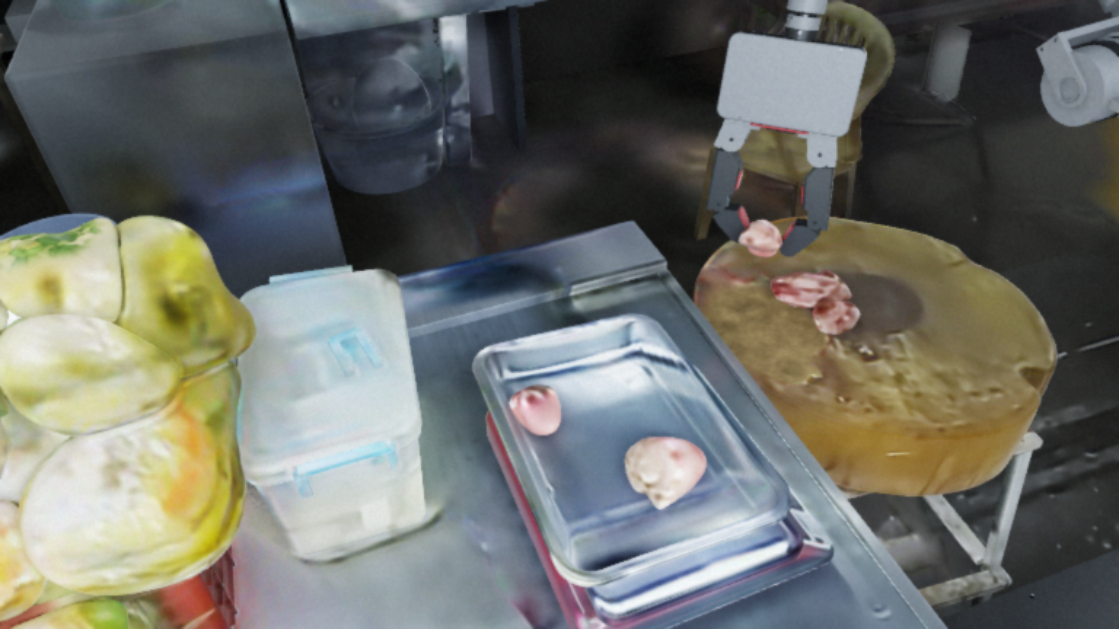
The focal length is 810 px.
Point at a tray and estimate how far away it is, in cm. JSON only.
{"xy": [580, 523], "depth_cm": 87.8}
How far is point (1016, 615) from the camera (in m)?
1.364
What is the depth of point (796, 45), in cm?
104.9
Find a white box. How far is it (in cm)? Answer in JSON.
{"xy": [369, 473], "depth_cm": 91.3}
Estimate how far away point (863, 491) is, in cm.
130.3
